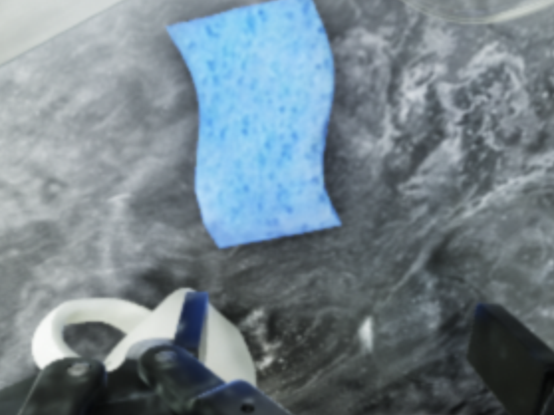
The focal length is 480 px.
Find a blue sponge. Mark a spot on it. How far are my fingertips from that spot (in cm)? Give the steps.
Where the fingertips would meet: at (333, 309), depth ≈ 16.9 cm
Blue sponge: at (253, 124), depth ≈ 24.2 cm
Ahead = object depth - fingertip depth = 24.2 - 16.9 = 7.3 cm
Right of the fingertips ≈ -2.5 cm
Down from the fingertips ≈ -8.2 cm
Straight-line distance = sqrt(ahead^2 + right^2 + down^2) = sqrt(7.3^2 + (-2.5)^2 + (-8.2)^2) = 11.3 cm
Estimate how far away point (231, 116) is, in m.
0.24
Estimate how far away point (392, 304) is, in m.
0.30
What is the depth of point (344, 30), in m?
0.25
